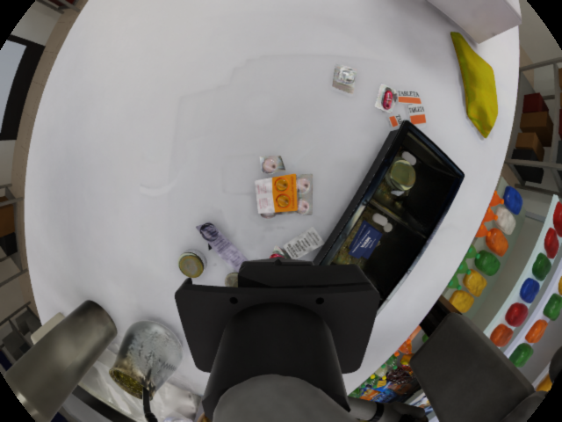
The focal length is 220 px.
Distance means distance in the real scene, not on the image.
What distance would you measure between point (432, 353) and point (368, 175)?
0.443 m

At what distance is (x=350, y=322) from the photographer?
100 millimetres

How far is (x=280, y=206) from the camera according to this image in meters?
0.189

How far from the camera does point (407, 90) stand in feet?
0.553

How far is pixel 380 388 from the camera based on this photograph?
1225mm

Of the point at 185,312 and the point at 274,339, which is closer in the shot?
the point at 274,339

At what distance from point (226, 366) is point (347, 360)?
0.078 m

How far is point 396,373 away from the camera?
1134 mm

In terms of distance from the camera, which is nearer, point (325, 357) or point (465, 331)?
point (325, 357)

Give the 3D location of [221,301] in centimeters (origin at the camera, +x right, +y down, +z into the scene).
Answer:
(-2.8, 4.3, 9.7)

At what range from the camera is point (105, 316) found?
222 millimetres

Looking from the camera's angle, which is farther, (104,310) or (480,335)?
(480,335)

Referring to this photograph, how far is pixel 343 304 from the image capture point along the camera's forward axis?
9.7 cm

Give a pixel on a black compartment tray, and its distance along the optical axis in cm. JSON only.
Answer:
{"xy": [427, 207], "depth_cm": 17.8}

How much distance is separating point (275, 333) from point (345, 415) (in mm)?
42

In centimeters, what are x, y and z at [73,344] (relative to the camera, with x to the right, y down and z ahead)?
(-25.2, 16.1, 15.0)

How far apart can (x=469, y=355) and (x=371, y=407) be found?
31.0cm

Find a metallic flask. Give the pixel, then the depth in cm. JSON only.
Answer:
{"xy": [74, 346], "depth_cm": 14.9}

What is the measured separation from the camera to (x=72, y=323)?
0.171 meters
